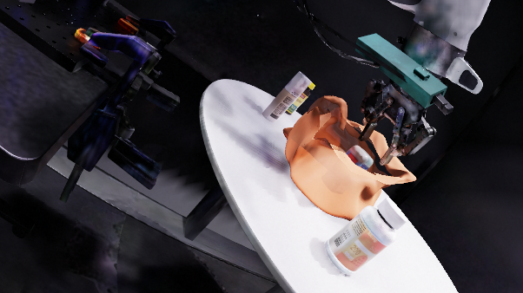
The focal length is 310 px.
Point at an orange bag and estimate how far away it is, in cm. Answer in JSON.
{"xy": [311, 136], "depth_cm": 48.4}
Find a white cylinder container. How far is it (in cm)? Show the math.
Pixel: (273, 110)
Edges: (267, 119), (290, 93)
Apparent span = √((290 − 267)² + (119 − 93)²) = 35 px
Actual span ≈ 7.2 cm
Depth = focal length × actual span / apparent span = 310 × 7.2 / 35 = 63.8 cm
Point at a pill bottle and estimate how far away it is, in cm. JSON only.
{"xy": [362, 235], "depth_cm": 32.5}
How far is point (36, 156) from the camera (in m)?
0.16
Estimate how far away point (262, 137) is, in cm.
52.5
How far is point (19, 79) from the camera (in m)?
0.20
